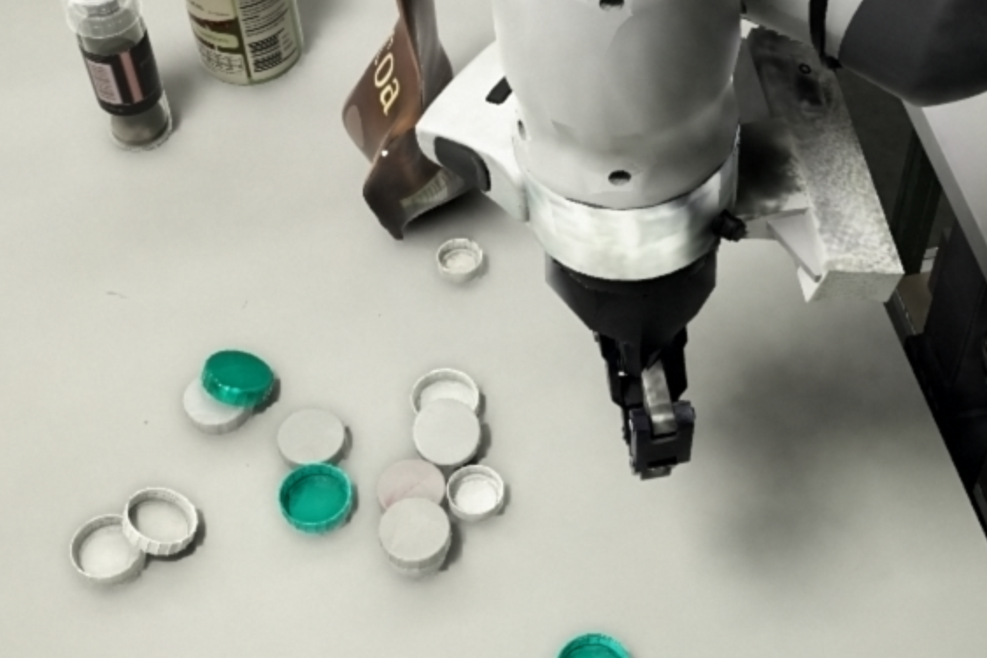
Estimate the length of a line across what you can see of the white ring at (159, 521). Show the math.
Real size ~ 4.2 cm
Edges: (120, 521), (197, 521)
Size in pixels = 197 - 120 = 77 px
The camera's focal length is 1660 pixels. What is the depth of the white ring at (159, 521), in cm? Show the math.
Distance from the camera = focal length * real size / size in pixels = 1660 * 4.2 / 77 = 90.5 cm
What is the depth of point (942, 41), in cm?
56.6
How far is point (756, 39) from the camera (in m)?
0.71
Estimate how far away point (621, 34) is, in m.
0.54
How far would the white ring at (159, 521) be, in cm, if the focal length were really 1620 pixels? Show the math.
Distance from the camera = focal length * real size / size in pixels = 1620 * 4.2 / 77 = 88.4 cm
